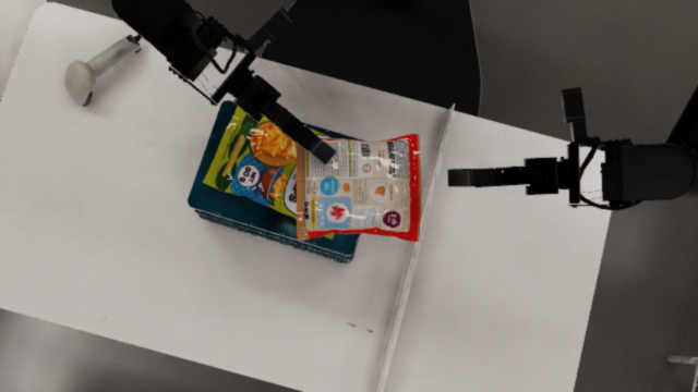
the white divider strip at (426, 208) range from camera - 158 cm
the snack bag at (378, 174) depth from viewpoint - 129 cm
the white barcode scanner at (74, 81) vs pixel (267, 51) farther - Pixel (267, 51)
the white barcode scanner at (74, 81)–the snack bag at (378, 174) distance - 66 cm
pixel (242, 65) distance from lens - 125 cm
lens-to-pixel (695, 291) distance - 238 cm
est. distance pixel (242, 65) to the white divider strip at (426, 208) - 50 cm
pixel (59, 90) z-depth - 164 cm
